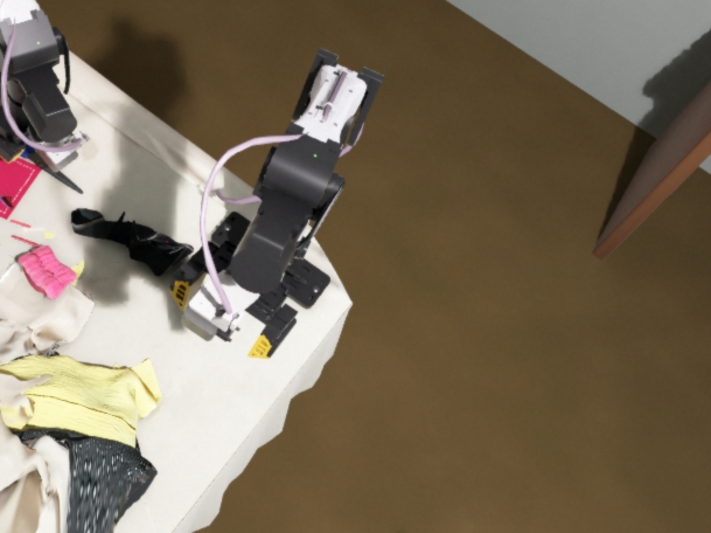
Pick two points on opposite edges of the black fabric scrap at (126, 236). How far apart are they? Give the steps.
Physical size: about 18.9 cm
Endpoints: (72, 210), (177, 262)
Size in the image = sqrt((177 - 72)^2 + (262 - 210)^2) = 117 px
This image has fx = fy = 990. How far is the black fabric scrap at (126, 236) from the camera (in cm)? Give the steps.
Depth = focal length * physical size / size in the image = 990 * 18.9 / 117 = 159.9 cm
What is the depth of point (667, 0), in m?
2.688
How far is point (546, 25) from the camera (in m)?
2.959
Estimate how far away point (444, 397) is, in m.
2.395
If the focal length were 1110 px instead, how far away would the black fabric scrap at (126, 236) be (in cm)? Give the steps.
Depth = focal length * physical size / size in the image = 1110 * 18.9 / 117 = 179.3 cm
